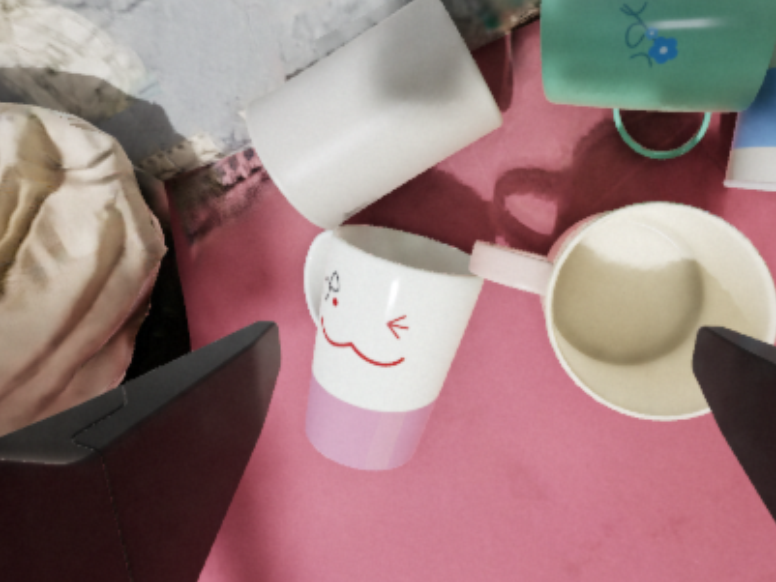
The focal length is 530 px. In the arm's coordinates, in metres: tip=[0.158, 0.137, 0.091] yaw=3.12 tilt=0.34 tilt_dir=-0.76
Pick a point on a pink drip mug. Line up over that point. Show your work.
Pink drip mug: at (606, 285)
Where the gripper would land: (528, 269)
Gap right in the image: about 0.035 m
Gap up in the image: about -0.018 m
Image right, in the arm's axes = (cos(yaw), sin(yaw)) = (cos(3.12), sin(3.12)) = (-1.000, 0.022)
Image up, in the arm's axes = (-sin(yaw), cos(yaw)) = (-0.022, -1.000)
Move = gap right * image right + gap up * image up = 0.035 * (-1.000, 0.022) + (-0.018) * (-0.022, -1.000) = (-0.035, 0.019) m
New position = tip + move = (0.158, 0.137) + (-0.035, 0.019) = (0.123, 0.156) m
Length of the move = sqrt((-0.035)^2 + 0.019^2) = 0.040 m
Lined up before the move (within 0.02 m)? 0.040 >= 0.02, so no
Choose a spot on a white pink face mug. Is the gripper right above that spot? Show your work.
White pink face mug: at (401, 283)
Where the gripper would land: (528, 269)
Gap right in the image: about -0.055 m
Gap up in the image: about -0.009 m
Image right, in the arm's axes = (cos(yaw), sin(yaw)) = (cos(3.12), sin(3.12)) = (-1.000, 0.022)
Image up, in the arm's axes = (-sin(yaw), cos(yaw)) = (-0.022, -1.000)
Move = gap right * image right + gap up * image up = -0.055 * (-1.000, 0.022) + (-0.009) * (-0.022, -1.000) = (0.055, 0.008) m
New position = tip + move = (0.158, 0.137) + (0.055, 0.008) = (0.213, 0.145) m
Length of the move = sqrt(0.055^2 + 0.008^2) = 0.056 m
Lined up (within 0.02 m)? 0.056 >= 0.02, so no
